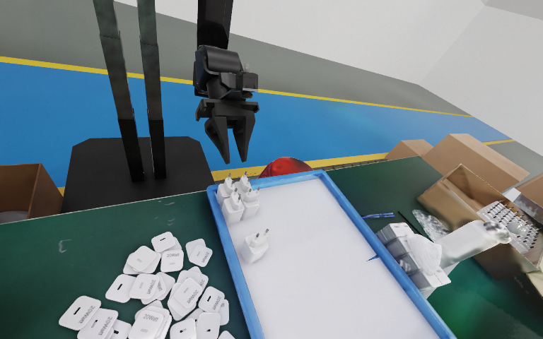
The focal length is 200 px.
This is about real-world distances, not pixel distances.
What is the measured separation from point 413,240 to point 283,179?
0.319 meters

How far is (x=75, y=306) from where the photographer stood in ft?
0.806

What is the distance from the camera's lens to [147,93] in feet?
2.235

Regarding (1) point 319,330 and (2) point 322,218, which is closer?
(1) point 319,330

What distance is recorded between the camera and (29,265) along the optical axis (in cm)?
26.0

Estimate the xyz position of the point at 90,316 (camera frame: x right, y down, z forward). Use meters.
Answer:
(-0.226, 0.182, 0.243)

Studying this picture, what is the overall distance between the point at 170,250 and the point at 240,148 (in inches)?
8.23

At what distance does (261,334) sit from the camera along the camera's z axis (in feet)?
0.869

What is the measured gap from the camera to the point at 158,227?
34.6 centimetres

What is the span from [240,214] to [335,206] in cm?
27.0

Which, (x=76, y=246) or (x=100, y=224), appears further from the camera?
(x=100, y=224)

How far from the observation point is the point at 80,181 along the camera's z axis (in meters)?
0.851

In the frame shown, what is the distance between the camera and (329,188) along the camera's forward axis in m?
0.549

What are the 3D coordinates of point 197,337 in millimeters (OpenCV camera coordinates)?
(-99, 225, 260)

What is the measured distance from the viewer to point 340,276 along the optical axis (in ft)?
1.255

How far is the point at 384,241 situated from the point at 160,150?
0.903m

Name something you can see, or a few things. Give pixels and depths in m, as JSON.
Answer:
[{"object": "loose white face plate", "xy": [103, 316], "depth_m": 0.246}, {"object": "blue tray", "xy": [374, 241], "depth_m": 0.452}, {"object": "white charger", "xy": [250, 202], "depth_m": 0.382}]

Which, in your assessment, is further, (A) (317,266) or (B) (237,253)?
(A) (317,266)
